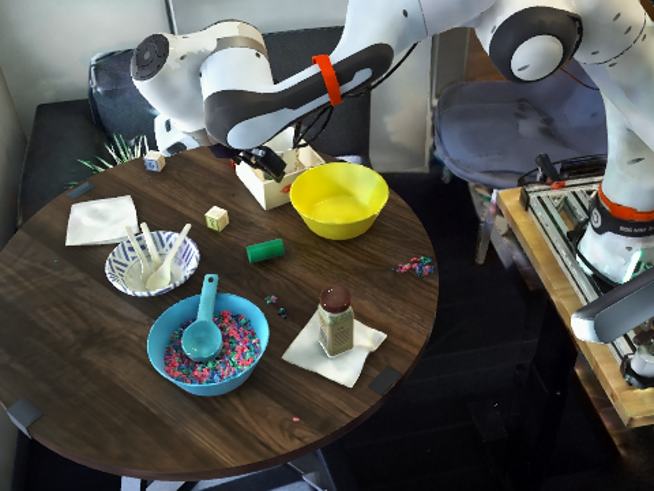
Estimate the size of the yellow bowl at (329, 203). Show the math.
True size ~ 16.9 cm
Edges: (291, 201), (386, 201)
Size in the image = 386 - 291 = 95 px
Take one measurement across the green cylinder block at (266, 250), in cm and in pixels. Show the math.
True size ~ 6.2 cm
Edges: (248, 255), (283, 246)
Size in the image = sqrt((283 - 248)**2 + (255 - 246)**2) = 36 px
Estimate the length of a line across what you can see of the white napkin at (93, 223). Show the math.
True size ~ 12.1 cm
Edges: (68, 227), (136, 217)
Size in the image = sqrt((136 - 68)**2 + (227 - 217)**2) = 69 px
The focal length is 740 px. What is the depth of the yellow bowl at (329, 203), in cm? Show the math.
Distance from the camera = focal length * true size / size in the image = 740 * 16.9 / 95 = 131.6 cm
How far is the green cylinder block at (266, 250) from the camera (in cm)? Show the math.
Distance from the camera = focal length * true size / size in the image = 740 * 6.2 / 36 = 127.4 cm
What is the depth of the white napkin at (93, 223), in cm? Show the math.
Distance from the camera = focal length * true size / size in the image = 740 * 12.1 / 69 = 129.8 cm
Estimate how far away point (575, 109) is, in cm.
273.6
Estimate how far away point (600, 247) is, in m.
1.34
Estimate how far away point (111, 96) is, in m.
2.32
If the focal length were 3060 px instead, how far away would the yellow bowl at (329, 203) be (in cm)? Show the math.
Distance from the camera = focal length * true size / size in the image = 3060 * 16.9 / 95 = 544.4 cm
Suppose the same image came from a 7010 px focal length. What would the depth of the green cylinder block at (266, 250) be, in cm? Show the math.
Distance from the camera = focal length * true size / size in the image = 7010 * 6.2 / 36 = 1207.3 cm
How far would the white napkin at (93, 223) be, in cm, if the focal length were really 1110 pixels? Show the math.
Distance from the camera = focal length * true size / size in the image = 1110 * 12.1 / 69 = 194.7 cm
